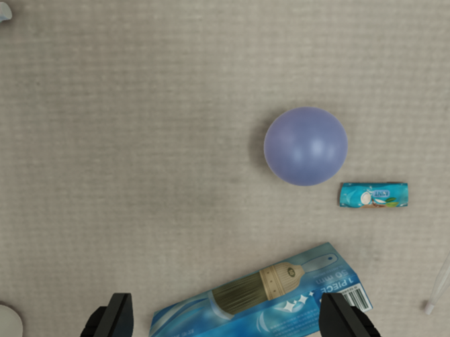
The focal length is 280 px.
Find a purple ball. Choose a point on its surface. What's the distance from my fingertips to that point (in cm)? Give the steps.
Where the fingertips would meet: at (225, 299), depth ≈ 13.1 cm
Purple ball: at (303, 138), depth ≈ 19.6 cm
Forward = object depth − fingertip depth = 19.6 − 13.1 = 6.5 cm
Right of the fingertips ≈ 5.9 cm
Down from the fingertips ≈ -8.3 cm
Distance = √(forward² + right² + down²) = √(6.5² + 5.9² + (-8.3)²) = 12.1 cm
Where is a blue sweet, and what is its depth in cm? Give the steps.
Location: (357, 192)
Edge pixels: (340, 195), (408, 195)
Size in pixels = 408 − 340 = 68 px
True size ≈ 6.5 cm
Depth = focal length × true size ÷ size in pixels = 280 × 6.5 ÷ 68 = 26.8 cm
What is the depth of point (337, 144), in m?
0.197
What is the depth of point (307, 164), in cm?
19.8
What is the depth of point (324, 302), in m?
0.121
